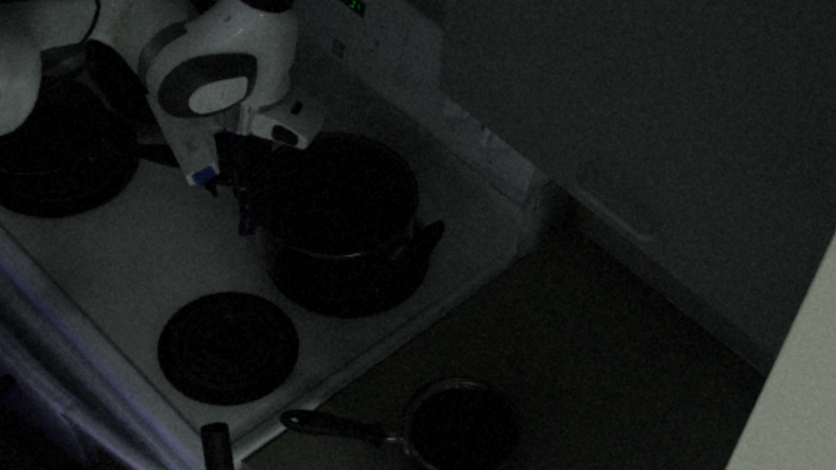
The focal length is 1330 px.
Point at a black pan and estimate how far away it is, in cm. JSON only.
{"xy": [344, 426], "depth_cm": 164.3}
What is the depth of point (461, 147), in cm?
185.6
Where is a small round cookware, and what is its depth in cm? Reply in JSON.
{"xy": [456, 408], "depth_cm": 163.2}
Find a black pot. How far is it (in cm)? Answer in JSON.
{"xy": [370, 276], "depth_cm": 181.7}
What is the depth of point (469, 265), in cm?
192.5
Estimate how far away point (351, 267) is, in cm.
178.5
